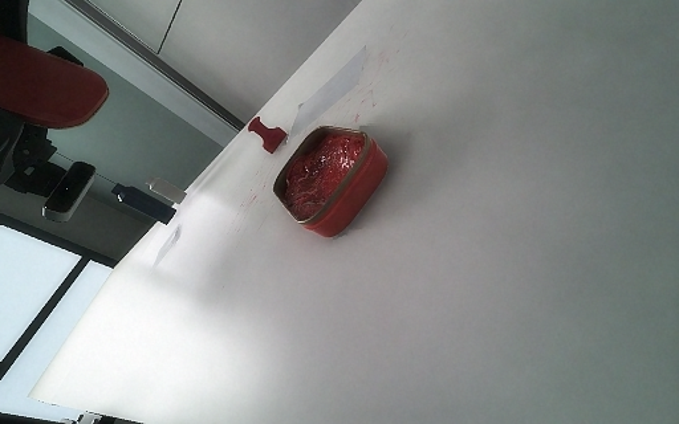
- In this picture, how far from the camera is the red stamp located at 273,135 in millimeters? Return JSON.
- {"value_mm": 473}
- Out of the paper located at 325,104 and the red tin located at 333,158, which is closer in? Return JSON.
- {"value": "red tin"}
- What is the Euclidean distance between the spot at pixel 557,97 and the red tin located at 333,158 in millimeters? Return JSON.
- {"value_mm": 176}
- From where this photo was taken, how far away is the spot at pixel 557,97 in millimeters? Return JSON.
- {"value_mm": 141}
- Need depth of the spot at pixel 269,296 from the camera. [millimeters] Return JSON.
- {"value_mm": 240}
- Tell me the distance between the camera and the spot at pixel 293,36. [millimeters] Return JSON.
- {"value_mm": 1144}
